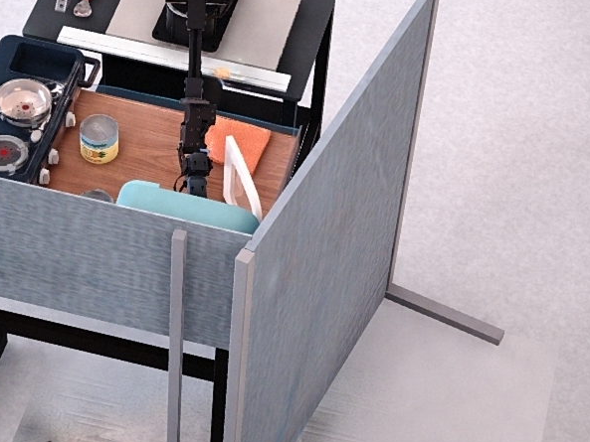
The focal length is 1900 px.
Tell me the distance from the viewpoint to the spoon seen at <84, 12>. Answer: Approximately 3.50 meters
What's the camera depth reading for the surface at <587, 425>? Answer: Approximately 3.79 meters
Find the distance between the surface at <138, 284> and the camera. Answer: Approximately 3.06 meters
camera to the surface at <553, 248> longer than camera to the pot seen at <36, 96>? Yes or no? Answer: Yes
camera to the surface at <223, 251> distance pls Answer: Approximately 2.95 meters
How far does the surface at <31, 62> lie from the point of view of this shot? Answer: Approximately 3.38 meters
